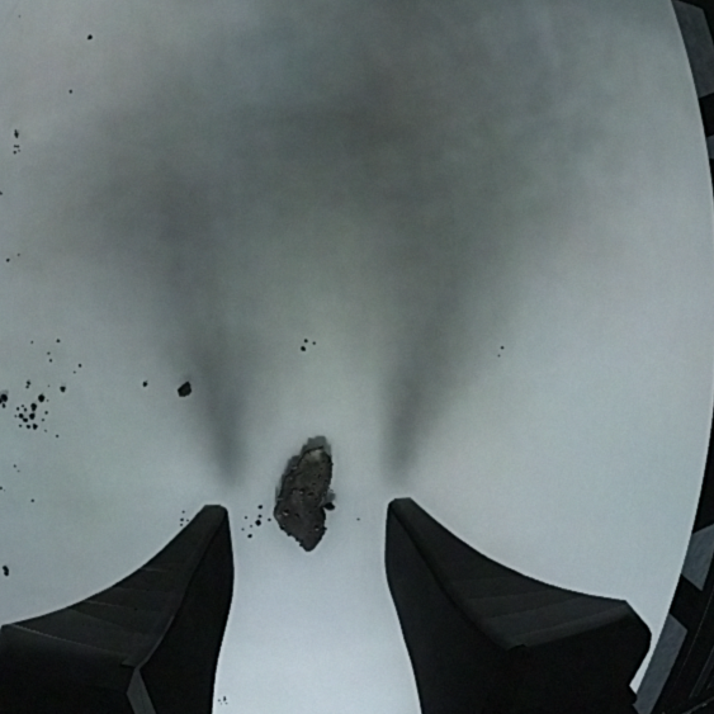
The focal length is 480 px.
As the crow flies, the surface at (x=344, y=357) to the surface at (x=297, y=478) is 3.5 cm.
Measured point to point, the surface at (x=145, y=34) and the surface at (x=710, y=327) are 20.9 cm apart.
The photo places the surface at (x=337, y=317) at a depth of 12.5 cm.
The range from the camera to the surface at (x=145, y=34) is 10.4 cm.
The camera depth at the surface at (x=329, y=302) is 12.4 cm.
